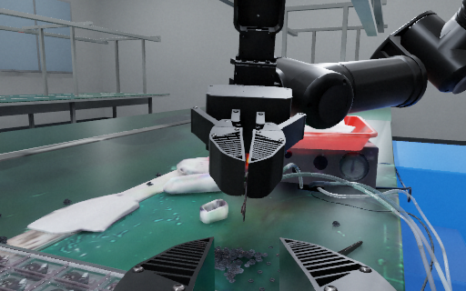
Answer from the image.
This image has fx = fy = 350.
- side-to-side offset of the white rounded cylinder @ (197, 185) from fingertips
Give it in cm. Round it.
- Left 6 centimetres
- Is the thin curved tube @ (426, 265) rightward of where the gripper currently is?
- Yes
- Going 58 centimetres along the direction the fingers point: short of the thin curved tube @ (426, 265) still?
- No
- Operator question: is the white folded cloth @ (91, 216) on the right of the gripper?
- No
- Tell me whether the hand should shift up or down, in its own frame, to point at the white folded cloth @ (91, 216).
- Down
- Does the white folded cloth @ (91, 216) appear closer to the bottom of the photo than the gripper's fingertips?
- No
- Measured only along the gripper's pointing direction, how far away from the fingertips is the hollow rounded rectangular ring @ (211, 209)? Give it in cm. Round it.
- 32 centimetres
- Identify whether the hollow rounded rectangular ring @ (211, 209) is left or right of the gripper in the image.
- Left
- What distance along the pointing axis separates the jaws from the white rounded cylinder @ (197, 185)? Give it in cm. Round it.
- 42 centimetres
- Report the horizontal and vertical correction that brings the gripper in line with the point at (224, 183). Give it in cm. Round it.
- Left 1 centimetre, up 3 centimetres
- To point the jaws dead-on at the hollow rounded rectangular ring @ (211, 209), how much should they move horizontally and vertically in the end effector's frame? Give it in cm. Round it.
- Left 3 centimetres, down 4 centimetres
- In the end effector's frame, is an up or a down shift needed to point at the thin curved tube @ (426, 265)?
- Down
